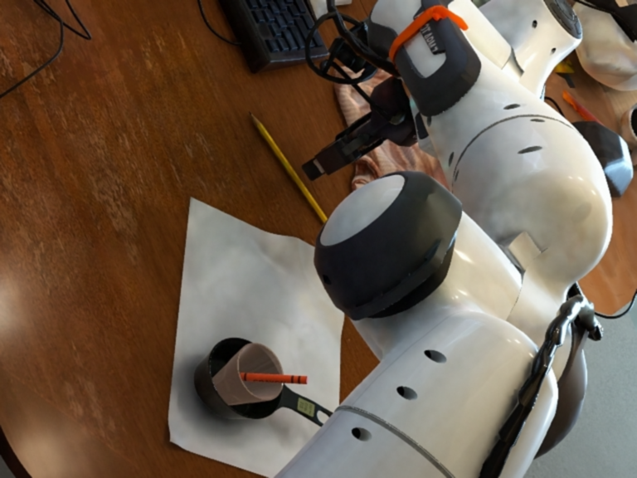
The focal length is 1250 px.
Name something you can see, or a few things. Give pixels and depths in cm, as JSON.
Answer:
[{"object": "yellow pencil", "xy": [313, 205], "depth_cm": 144.8}, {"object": "black cable", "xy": [59, 18], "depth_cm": 127.1}, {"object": "crayon", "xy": [299, 380], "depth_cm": 121.8}]

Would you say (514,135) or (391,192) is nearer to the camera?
(391,192)

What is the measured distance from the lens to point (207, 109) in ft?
4.59

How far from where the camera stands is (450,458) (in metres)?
0.67

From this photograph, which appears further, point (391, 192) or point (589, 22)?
point (589, 22)

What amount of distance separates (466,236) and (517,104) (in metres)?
0.18

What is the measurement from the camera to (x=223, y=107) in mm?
1417

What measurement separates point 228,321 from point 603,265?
29.14 inches

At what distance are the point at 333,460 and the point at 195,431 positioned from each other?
55.5 centimetres

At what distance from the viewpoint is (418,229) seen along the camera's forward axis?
2.511 ft

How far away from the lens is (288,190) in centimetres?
143.7

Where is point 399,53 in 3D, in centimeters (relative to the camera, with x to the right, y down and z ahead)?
(6.8, -15.6, 105.3)

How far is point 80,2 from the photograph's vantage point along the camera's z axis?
1329mm

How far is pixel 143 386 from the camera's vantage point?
1193mm

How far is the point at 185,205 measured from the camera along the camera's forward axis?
1320 millimetres

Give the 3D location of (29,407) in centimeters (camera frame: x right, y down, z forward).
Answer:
(-25.4, 14.8, 110.1)

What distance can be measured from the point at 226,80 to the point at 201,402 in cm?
40.1

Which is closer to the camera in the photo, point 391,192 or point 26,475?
point 391,192
